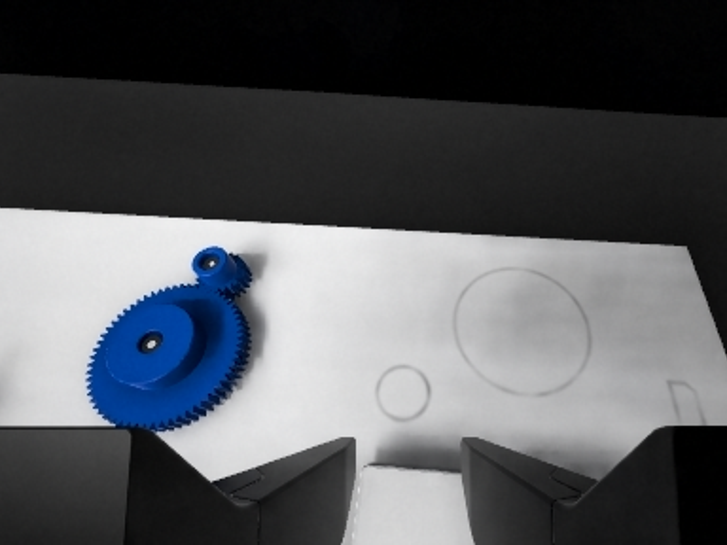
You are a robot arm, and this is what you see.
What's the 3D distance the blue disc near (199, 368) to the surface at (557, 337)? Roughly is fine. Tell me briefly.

Roughly 15 centimetres.

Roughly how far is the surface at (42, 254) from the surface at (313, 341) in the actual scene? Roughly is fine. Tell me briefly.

It's about 15 centimetres.

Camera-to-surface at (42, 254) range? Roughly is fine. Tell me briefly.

21 centimetres or so.

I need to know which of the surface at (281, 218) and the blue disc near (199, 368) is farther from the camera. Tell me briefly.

The surface at (281, 218) sits farther back.

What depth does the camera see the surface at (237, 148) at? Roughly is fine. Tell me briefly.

About 25 centimetres.

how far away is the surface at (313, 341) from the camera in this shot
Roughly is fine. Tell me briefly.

It's roughly 17 centimetres from the lens.

